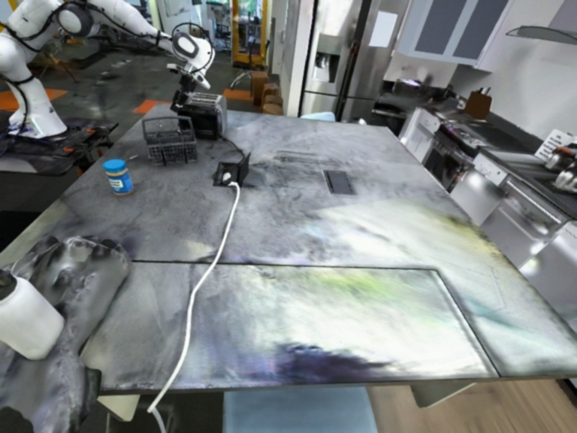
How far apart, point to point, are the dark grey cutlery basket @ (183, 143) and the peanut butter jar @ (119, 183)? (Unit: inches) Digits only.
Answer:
13.3
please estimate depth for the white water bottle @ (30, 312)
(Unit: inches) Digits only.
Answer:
19.7
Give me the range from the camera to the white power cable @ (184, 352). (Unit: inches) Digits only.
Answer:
23.8
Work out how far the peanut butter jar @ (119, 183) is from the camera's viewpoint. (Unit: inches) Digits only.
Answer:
39.0
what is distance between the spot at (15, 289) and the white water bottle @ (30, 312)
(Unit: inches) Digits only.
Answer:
2.3
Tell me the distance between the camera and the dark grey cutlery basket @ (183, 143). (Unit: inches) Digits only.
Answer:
46.8
